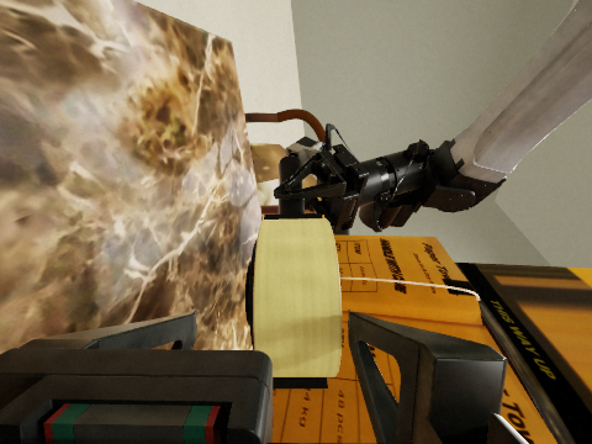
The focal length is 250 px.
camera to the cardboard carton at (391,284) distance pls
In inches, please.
38.9 inches
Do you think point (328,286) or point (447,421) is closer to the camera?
Point (447,421)
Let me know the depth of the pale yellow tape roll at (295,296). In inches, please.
5.3 inches
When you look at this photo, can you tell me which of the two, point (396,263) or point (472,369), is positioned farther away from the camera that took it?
Point (396,263)
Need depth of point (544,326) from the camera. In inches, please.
32.0 inches
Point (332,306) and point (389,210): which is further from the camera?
Point (389,210)
